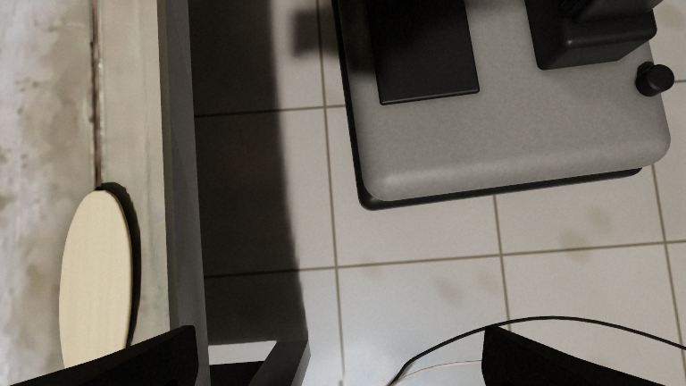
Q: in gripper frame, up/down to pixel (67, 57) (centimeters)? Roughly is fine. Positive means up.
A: 8
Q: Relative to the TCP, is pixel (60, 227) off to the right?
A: No.
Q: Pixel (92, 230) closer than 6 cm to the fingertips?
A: No.
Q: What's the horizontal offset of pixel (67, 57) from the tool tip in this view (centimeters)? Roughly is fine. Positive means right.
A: -14
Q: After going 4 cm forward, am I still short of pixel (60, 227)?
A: Yes.
